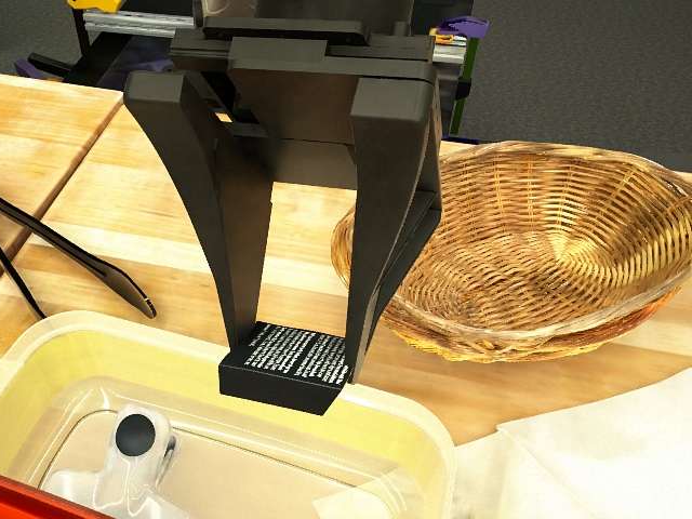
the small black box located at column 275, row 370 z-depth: 245 mm
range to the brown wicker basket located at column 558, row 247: 472 mm
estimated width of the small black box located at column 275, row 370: 47 mm
